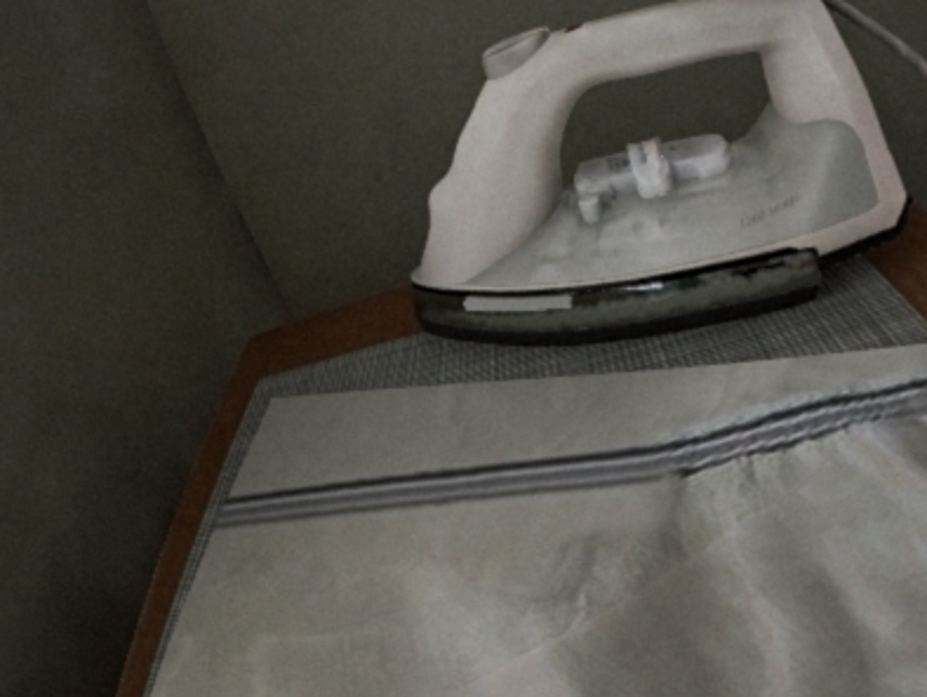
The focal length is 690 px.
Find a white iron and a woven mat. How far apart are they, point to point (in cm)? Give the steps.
White iron: pixel (645, 222), depth: about 29.6 cm
Woven mat: pixel (848, 309), depth: about 28.1 cm
Offset in the image plane: about 9.7 cm
Depth offset = 29.6 - 28.1 = 1.5 cm
Total distance = sqrt(offset in the image plane^2 + depth offset^2) = sqrt(9.7^2 + 1.5^2) = 9.8 cm
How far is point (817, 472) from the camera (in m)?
0.212
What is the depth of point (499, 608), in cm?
20.4
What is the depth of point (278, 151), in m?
0.577
